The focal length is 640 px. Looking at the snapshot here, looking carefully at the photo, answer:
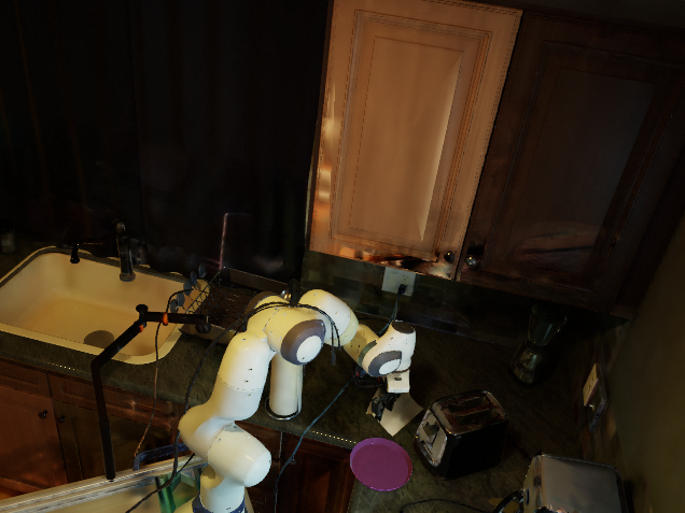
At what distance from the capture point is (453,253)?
1777 millimetres

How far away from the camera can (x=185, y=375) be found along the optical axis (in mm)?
2097

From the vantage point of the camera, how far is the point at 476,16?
1440 mm

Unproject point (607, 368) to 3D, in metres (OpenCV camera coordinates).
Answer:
(0.791, 0.334, 1.905)

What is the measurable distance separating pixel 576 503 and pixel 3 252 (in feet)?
7.355

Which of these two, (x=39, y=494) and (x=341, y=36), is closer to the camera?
(x=341, y=36)

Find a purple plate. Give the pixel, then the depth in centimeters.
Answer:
(367, 465), 188.1 centimeters

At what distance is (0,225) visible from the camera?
2.486 metres

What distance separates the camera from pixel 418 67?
5.019ft

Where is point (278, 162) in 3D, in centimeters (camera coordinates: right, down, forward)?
(-21.9, -31.9, 216.3)

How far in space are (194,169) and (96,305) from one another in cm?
85.5

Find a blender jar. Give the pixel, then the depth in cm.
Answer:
(545, 328), 211.0 cm

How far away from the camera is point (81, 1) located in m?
2.026

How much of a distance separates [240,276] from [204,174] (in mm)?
421

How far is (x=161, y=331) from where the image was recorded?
259.8 centimetres

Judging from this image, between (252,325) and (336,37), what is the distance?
71.9 cm

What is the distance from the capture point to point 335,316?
151.1 cm

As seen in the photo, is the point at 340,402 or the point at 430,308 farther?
the point at 430,308

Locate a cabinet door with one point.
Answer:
(383, 143)
